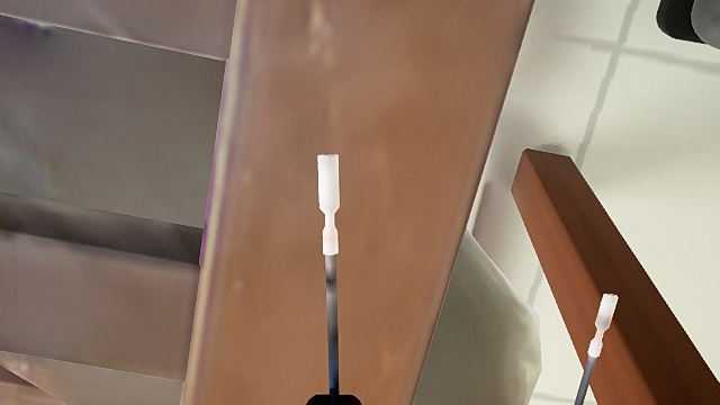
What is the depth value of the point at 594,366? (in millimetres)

Looks like 148 millimetres.

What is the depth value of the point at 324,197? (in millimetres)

Looks like 94 millimetres.

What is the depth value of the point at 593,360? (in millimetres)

Looks like 146 millimetres.

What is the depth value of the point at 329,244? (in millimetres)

Looks like 97 millimetres.

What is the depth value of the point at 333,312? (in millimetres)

Looks like 102 millimetres.

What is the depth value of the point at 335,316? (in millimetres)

Looks like 102 millimetres.

